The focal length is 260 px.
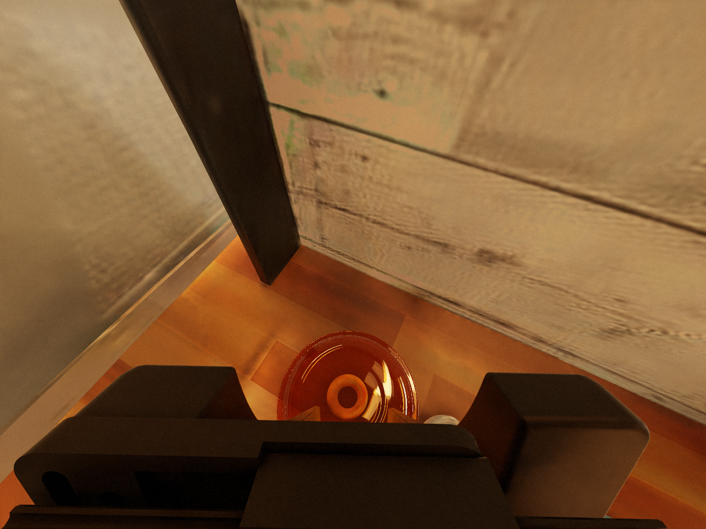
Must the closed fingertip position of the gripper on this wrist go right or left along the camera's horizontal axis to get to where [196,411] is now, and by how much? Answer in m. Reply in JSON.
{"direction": "left", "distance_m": 0.024}

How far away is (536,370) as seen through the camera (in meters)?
0.174

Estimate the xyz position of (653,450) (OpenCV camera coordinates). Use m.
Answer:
(0.176, 0.109, 0.151)

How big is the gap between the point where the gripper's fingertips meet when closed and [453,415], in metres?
0.065

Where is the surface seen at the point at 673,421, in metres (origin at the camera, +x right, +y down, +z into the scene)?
(0.196, 0.096, 0.159)

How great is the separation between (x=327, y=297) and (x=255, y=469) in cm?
17.0

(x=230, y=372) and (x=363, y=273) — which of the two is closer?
(x=230, y=372)

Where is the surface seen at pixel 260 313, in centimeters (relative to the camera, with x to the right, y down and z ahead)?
(-7.0, 3.7, 19.5)

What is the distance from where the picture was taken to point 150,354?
17.9cm

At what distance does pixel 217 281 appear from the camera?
209mm

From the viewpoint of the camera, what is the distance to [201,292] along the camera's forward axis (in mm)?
204

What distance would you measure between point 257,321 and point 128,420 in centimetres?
16.2

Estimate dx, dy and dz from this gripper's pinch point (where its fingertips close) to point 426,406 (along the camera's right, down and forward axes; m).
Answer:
(0.046, 0.007, 0.019)

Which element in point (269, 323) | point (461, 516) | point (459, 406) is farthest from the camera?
point (269, 323)

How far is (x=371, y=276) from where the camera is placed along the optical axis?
0.212m

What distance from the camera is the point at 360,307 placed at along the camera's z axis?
198mm

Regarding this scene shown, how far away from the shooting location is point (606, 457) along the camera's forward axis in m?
0.040

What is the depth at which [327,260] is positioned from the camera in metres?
0.220

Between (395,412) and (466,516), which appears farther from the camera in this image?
(395,412)

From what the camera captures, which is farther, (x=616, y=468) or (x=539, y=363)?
(x=539, y=363)

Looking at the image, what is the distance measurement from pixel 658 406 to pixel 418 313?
156 mm

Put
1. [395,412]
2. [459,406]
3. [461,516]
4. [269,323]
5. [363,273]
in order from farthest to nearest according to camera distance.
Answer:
[363,273] → [269,323] → [459,406] → [395,412] → [461,516]

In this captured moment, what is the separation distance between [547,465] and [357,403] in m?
0.119

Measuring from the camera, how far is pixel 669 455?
150 mm

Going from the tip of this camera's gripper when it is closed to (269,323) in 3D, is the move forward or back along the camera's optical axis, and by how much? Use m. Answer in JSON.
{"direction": "forward", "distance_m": 0.048}

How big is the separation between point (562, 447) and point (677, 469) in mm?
206

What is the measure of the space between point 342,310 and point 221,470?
16.5 centimetres
